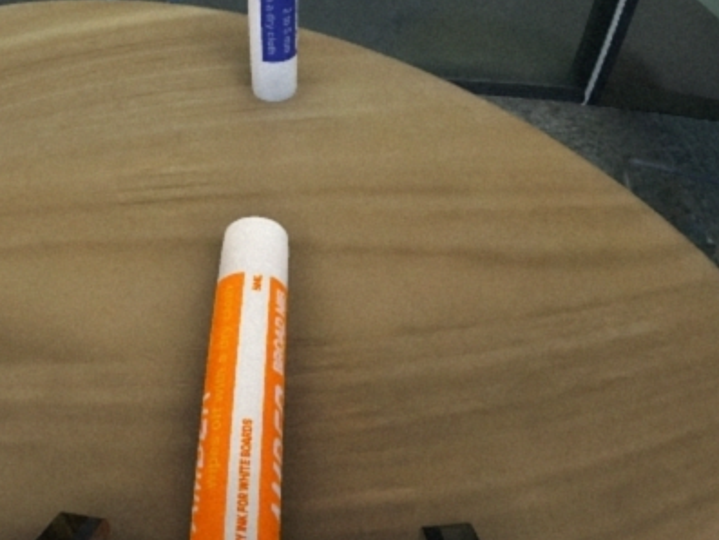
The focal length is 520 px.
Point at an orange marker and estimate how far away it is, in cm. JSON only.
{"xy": [256, 279], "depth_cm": 12.0}
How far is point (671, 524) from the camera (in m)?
0.094
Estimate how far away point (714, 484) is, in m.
0.099
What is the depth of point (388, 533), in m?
0.099
